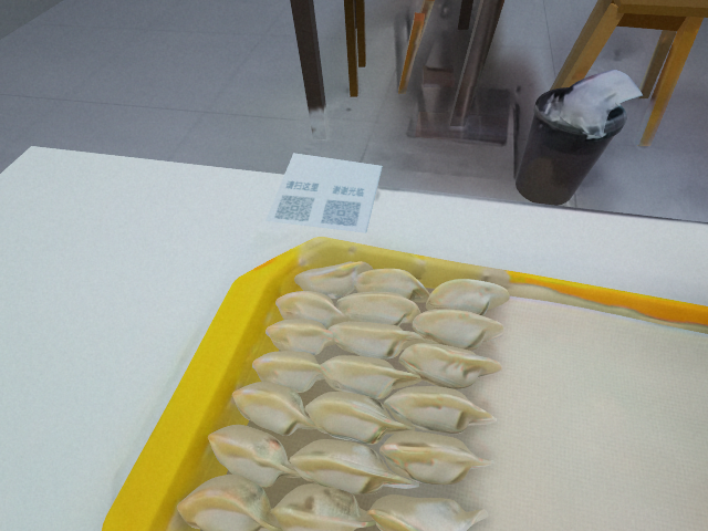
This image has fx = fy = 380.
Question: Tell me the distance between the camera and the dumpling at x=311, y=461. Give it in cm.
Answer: 20.4 cm

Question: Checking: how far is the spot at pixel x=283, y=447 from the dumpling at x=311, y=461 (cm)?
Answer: 3.1 cm

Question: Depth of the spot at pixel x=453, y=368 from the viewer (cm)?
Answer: 23.4 cm

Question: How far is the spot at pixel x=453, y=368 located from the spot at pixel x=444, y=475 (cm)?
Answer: 5.9 cm

